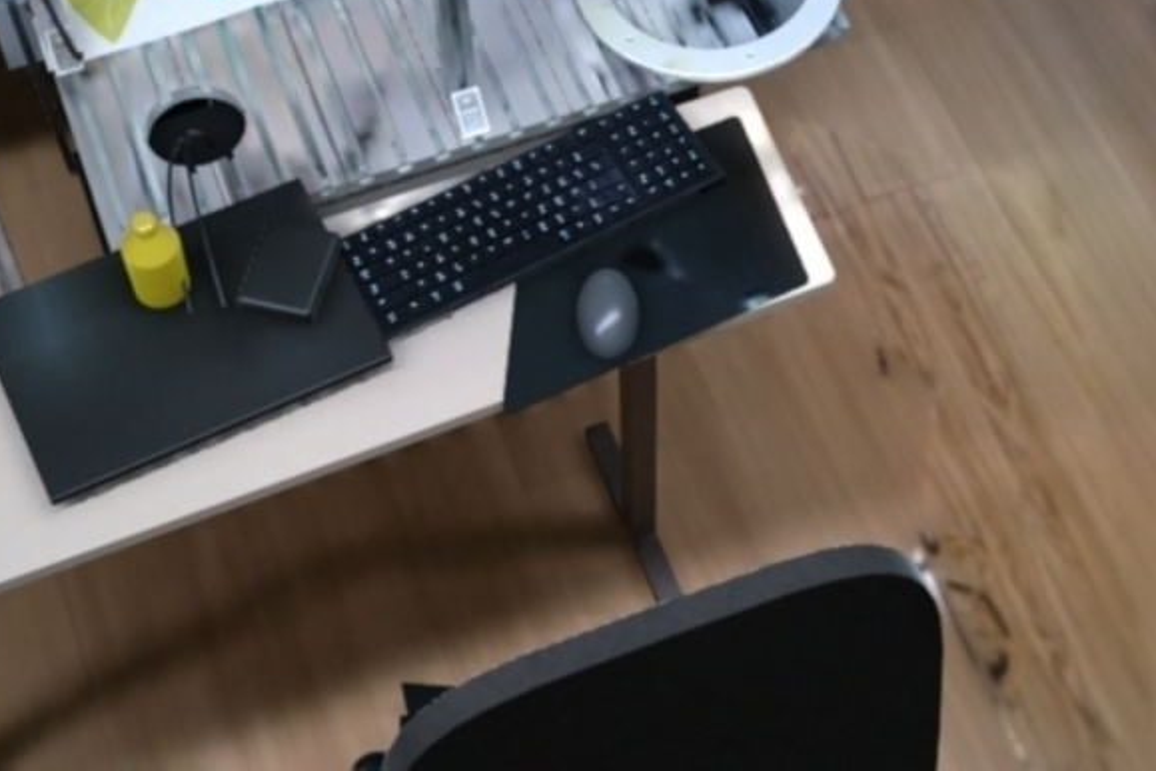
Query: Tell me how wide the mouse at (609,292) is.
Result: 0.06 metres.
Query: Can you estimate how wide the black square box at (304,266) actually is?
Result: 0.08 metres.
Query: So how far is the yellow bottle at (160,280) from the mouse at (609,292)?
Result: 0.42 metres.
